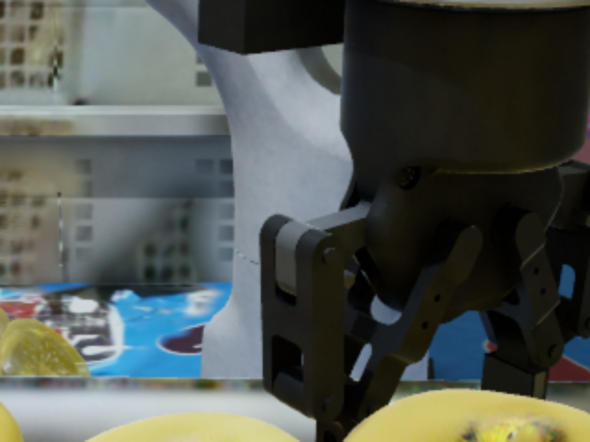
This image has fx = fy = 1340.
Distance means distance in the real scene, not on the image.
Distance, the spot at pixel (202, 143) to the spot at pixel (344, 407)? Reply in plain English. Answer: Taking depth into account, the spot at pixel (202, 143) and the spot at pixel (344, 407) are 762 mm apart.
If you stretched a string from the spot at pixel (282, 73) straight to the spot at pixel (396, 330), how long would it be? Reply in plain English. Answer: The spot at pixel (396, 330) lies at a distance from the spot at pixel (282, 73) of about 403 mm.
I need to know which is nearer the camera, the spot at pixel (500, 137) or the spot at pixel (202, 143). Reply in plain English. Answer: Weighing the spot at pixel (500, 137) against the spot at pixel (202, 143) for camera distance, the nearer is the spot at pixel (500, 137).
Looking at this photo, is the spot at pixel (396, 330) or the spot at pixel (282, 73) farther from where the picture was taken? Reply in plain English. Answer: Between the spot at pixel (396, 330) and the spot at pixel (282, 73), the one lying at greater depth is the spot at pixel (282, 73).
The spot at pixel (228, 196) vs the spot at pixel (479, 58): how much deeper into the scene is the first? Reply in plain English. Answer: Seen from the camera, the spot at pixel (228, 196) lies further off than the spot at pixel (479, 58) by about 803 mm.
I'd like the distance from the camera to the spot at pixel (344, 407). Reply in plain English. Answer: In camera coordinates, the spot at pixel (344, 407) has a depth of 410 mm.
